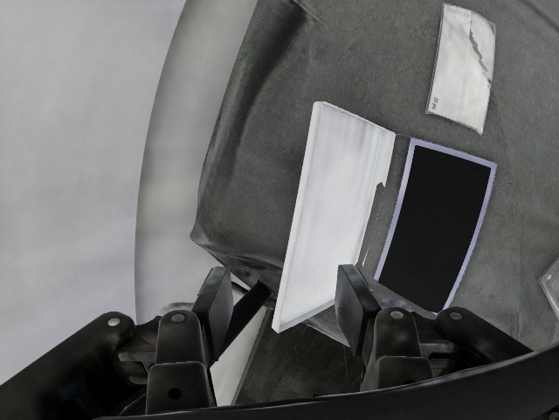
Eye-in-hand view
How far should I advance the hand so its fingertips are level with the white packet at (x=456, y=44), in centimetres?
11.4 centimetres
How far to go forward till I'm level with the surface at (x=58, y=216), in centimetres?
2.5 centimetres
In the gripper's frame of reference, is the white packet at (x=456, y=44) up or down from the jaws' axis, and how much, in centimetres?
18.9 centimetres up
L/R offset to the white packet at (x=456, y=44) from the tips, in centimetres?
18.5 centimetres to the right
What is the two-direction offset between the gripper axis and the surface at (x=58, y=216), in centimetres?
15.6 centimetres to the left / 2.5 centimetres up
